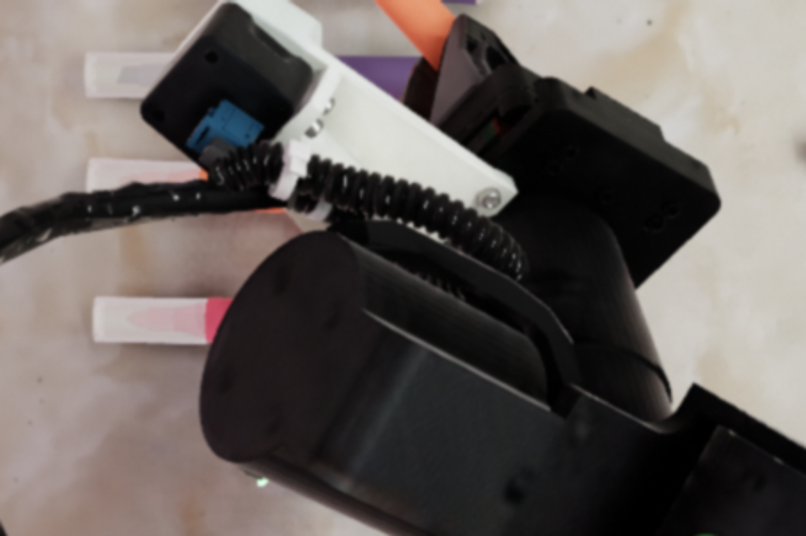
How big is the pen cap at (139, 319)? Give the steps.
Real size ~ 3.6 cm
Endpoints: (92, 319), (203, 321)
Size in pixels = sqrt((203 - 92)**2 + (321 - 319)**2) = 111 px
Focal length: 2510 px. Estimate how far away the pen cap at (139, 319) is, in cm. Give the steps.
Depth = focal length * real size / size in pixels = 2510 * 3.6 / 111 = 81.4 cm
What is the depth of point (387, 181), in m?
0.607
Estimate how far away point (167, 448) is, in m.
0.836
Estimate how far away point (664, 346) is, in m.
0.835
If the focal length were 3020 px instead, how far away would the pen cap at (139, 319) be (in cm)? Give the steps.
Depth = focal length * real size / size in pixels = 3020 * 3.6 / 111 = 97.9 cm
